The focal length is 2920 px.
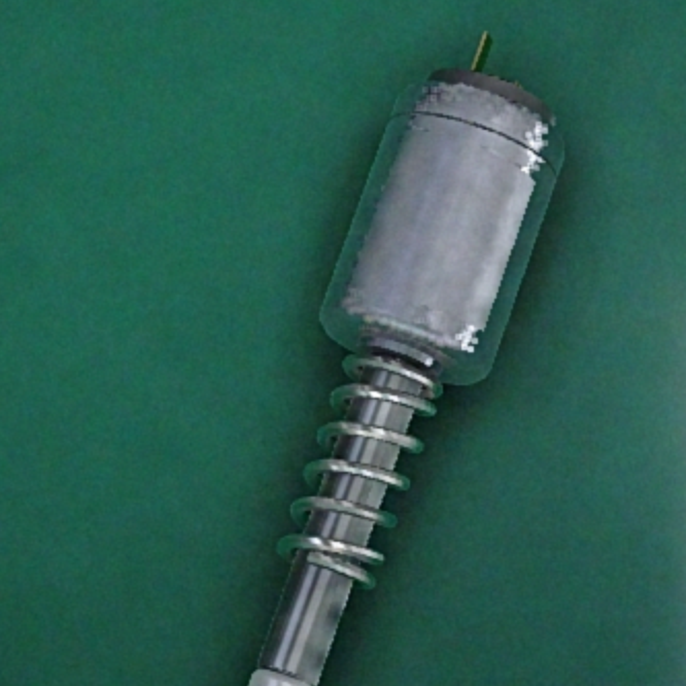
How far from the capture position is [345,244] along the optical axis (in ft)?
1.116

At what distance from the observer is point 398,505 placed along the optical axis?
346 millimetres

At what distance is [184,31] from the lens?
361 mm

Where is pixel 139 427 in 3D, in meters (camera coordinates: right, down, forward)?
(-0.024, 0.010, 0.349)

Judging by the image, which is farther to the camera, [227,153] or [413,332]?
[227,153]

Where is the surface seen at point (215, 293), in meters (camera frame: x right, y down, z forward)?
(-0.015, -0.006, 0.353)

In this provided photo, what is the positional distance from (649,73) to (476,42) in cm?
2.2

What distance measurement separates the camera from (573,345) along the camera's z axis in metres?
0.351

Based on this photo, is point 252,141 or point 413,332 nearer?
point 413,332

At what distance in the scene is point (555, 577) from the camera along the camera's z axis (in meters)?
0.344

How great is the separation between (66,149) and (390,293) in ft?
0.166

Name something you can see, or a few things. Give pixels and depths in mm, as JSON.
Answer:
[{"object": "silver coil spring", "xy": [415, 443], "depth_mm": 335}, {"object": "grey metal cylinder", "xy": [454, 256], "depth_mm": 332}]

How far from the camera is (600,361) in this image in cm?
35.0

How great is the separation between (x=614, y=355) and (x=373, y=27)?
51 mm

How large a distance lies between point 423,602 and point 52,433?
4.9 centimetres

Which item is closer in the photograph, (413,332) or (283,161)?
(413,332)

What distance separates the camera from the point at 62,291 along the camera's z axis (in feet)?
1.158

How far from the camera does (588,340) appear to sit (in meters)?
0.351
